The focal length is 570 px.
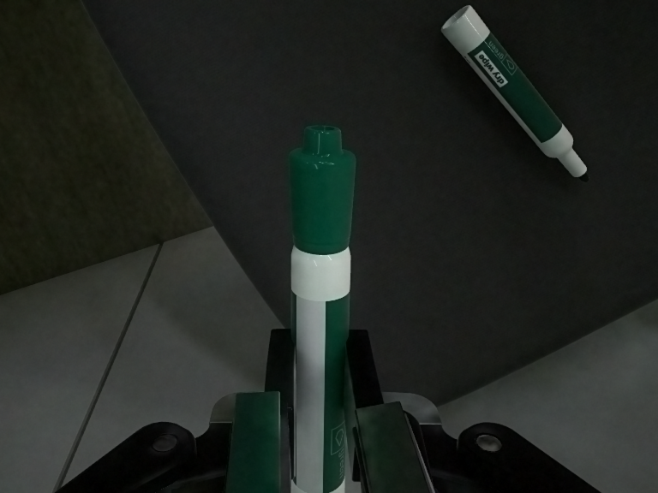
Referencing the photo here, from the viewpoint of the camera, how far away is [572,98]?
1.032 ft

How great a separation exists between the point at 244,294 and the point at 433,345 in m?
0.462

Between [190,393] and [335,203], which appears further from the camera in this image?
[190,393]

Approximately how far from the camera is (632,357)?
18.23 inches

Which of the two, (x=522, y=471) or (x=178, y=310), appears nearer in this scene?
(x=522, y=471)

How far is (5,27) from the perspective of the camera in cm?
93.6

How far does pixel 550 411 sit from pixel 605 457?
0.180ft

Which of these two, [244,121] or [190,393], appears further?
[190,393]

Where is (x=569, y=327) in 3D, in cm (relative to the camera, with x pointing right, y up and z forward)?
(14.8, -5.0, 35.8)

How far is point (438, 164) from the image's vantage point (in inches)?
12.56

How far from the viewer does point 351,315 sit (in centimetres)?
34.7

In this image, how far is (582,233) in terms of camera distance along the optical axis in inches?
13.38

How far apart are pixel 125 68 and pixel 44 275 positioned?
93.1 cm

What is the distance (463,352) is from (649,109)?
0.565ft

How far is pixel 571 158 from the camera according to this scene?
0.311 metres

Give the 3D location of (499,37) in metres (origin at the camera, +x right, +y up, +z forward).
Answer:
(0.088, 0.108, 0.299)

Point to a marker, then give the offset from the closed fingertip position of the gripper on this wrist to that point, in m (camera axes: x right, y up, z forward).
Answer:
(549,127), offset (0.117, 0.095, 0.134)

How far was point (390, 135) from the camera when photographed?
31.1cm
